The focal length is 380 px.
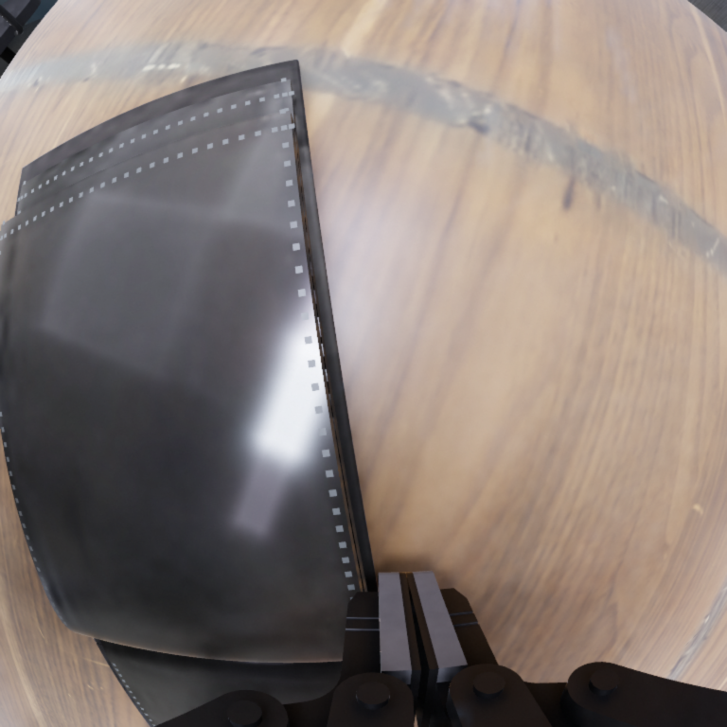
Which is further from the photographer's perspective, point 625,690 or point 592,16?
point 592,16

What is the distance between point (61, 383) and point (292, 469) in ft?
0.23

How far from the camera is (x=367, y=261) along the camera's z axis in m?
0.10

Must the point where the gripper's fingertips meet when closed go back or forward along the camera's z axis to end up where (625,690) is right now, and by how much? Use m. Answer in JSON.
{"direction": "back", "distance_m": 0.046}

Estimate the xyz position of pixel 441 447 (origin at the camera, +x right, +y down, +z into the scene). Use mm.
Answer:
(21, 23, 98)

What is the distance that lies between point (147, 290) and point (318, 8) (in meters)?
0.12

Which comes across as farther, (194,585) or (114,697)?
(114,697)

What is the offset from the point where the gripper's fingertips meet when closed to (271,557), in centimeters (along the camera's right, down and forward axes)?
(-3.2, -1.6, 0.2)

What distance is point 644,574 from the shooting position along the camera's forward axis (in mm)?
98

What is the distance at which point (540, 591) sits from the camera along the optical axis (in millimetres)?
98

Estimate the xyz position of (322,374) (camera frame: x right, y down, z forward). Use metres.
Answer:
(-0.009, 0.002, 0.080)

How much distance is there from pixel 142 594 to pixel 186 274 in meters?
0.09

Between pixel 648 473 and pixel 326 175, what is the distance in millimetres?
140

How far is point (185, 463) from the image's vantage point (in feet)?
0.26

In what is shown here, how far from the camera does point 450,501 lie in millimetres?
98

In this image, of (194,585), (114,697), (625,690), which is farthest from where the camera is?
(114,697)

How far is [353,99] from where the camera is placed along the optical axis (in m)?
0.10

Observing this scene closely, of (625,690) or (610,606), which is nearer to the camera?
(625,690)

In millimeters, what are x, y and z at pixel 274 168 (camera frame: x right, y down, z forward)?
(-22, -48, 82)

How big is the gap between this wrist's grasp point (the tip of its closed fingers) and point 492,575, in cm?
3.6

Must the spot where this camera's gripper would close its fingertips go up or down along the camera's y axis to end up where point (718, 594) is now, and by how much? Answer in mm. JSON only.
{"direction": "down", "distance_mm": 51}

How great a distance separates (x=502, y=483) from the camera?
9.8 cm

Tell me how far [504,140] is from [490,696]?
5.28 inches

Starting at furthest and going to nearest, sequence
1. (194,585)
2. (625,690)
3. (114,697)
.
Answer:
1. (114,697)
2. (194,585)
3. (625,690)

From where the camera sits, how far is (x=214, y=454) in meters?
0.08

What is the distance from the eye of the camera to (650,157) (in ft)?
0.32
